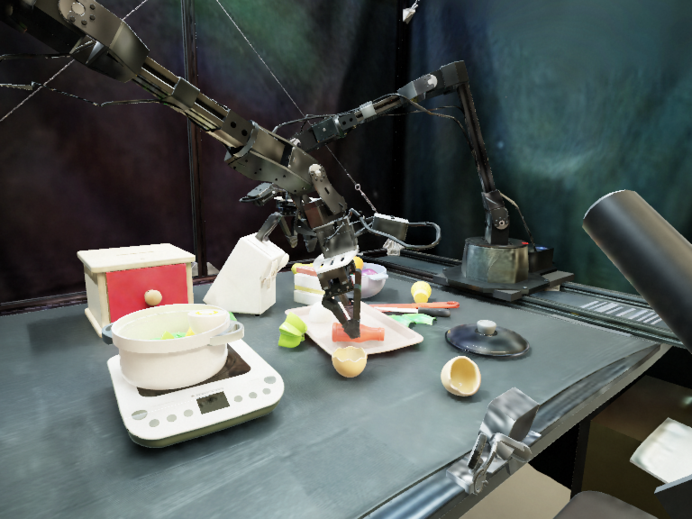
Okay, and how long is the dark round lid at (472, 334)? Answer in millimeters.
I'd say 117 millimeters.
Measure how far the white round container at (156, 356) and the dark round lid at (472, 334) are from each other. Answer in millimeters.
roughly 427 millimeters
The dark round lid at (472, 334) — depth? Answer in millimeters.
It's about 633 millimeters away.
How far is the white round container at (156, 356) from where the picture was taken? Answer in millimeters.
Roughly 413 millimeters.
